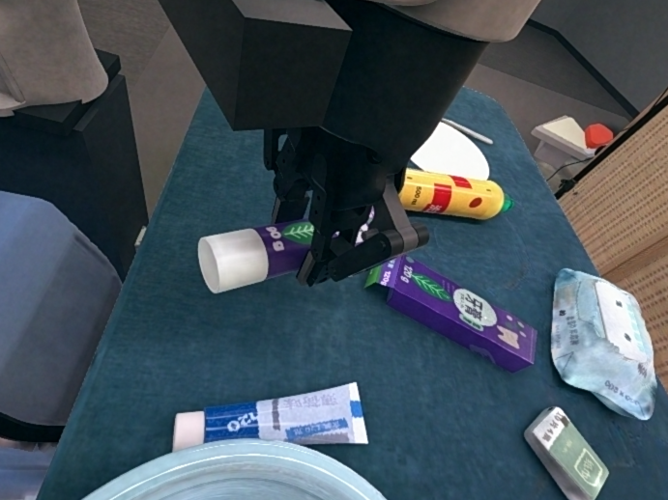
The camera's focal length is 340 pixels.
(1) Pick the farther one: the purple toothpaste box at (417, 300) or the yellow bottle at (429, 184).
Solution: The yellow bottle
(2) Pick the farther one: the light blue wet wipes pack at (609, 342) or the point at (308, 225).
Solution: The light blue wet wipes pack at (609, 342)
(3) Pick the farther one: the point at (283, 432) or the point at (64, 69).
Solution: The point at (64, 69)
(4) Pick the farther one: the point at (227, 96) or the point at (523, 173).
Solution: The point at (523, 173)
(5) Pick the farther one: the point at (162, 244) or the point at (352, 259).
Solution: The point at (162, 244)
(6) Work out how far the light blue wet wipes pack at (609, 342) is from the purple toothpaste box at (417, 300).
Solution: 23.1 cm
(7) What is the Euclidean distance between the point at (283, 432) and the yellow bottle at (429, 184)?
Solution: 36.6 cm
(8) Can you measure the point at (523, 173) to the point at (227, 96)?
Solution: 78.3 cm
